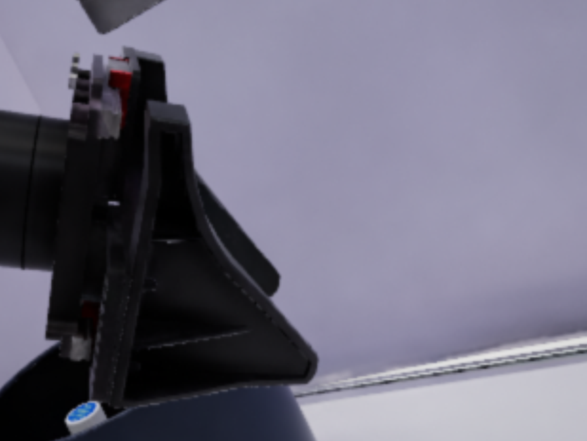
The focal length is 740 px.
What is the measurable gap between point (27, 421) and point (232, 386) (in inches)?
15.52

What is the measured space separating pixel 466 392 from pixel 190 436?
415 millimetres

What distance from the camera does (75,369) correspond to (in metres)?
0.637

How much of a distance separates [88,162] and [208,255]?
51 mm

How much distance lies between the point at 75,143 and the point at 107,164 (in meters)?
0.042

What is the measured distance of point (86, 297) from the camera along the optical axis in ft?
0.862

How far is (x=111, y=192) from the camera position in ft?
0.904

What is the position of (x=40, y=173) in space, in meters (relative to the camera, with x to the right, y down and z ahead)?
(-0.085, -0.016, 0.243)

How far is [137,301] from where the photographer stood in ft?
0.750

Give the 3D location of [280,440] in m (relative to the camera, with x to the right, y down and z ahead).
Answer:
(-0.010, 0.153, 0.511)

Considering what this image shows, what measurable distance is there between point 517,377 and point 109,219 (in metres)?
0.619

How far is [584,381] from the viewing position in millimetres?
729

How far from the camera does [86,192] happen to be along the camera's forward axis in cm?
23.6

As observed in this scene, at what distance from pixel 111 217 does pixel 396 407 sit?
2.019 feet

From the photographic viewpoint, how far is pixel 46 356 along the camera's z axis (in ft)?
2.035

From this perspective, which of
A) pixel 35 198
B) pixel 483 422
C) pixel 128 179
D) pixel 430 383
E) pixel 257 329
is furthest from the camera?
pixel 430 383

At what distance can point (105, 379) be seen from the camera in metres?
0.236

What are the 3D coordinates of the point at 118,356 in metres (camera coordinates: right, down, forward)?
(-0.057, 0.044, 0.235)

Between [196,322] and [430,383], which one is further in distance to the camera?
[430,383]

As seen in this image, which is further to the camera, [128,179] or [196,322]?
[128,179]

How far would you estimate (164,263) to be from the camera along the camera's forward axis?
0.247 metres

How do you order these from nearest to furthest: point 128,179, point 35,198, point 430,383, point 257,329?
point 35,198 < point 257,329 < point 128,179 < point 430,383
